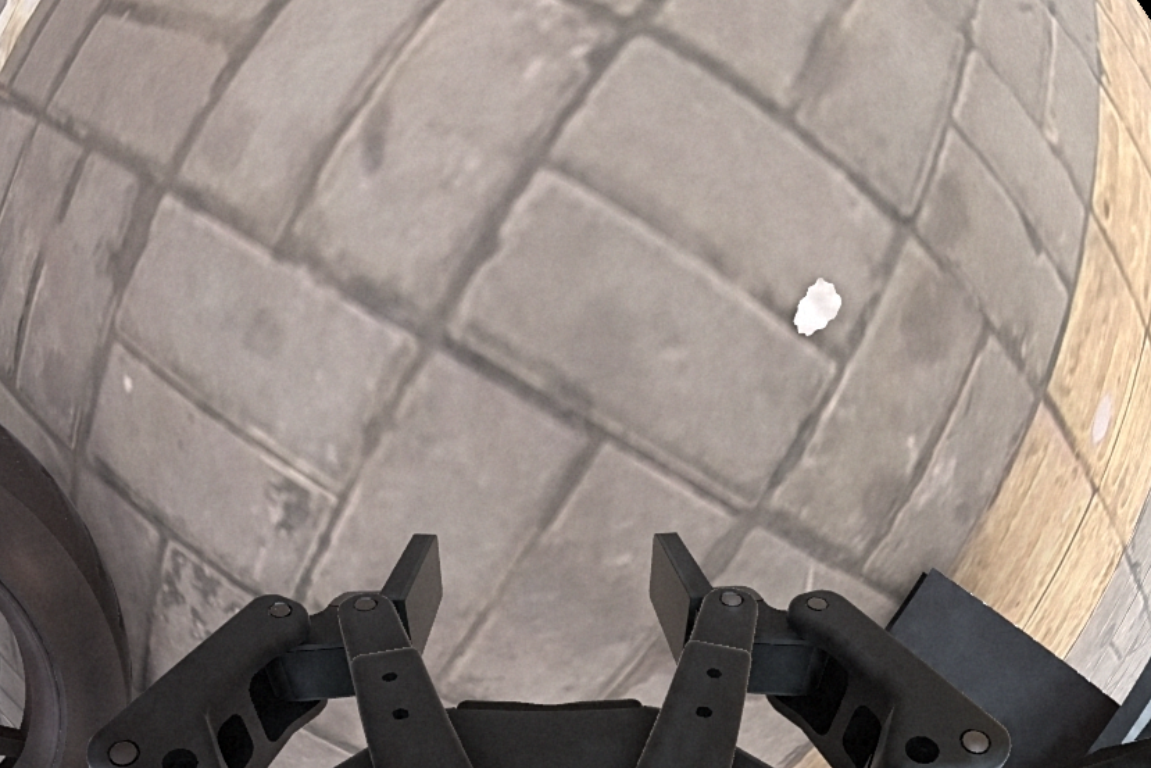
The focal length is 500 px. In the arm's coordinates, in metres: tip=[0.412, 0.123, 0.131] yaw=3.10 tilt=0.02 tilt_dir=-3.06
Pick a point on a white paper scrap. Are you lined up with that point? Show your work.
White paper scrap: pixel (817, 315)
Going straight down, the gripper lands at: (540, 458)
Error right in the image ≈ 0.150 m
Error up in the image ≈ 0.076 m
Image right, in the arm's axes = (cos(yaw), sin(yaw)) = (cos(3.10), sin(3.10)) = (-0.999, 0.042)
Image up, in the arm's axes = (-sin(yaw), cos(yaw)) = (-0.042, -0.999)
Move = error right × image right + error up × image up = 0.150 × (-0.999, 0.042) + 0.076 × (-0.042, -0.999) = (-0.153, -0.070) m
Target = tip + move = (0.412, 0.123) + (-0.153, -0.070) = (0.259, 0.053) m
Distance to move = √((-0.153)² + (-0.070)²) = 0.168 m
Lined up (within 0.02 m)? 0.168 ≥ 0.02, so no
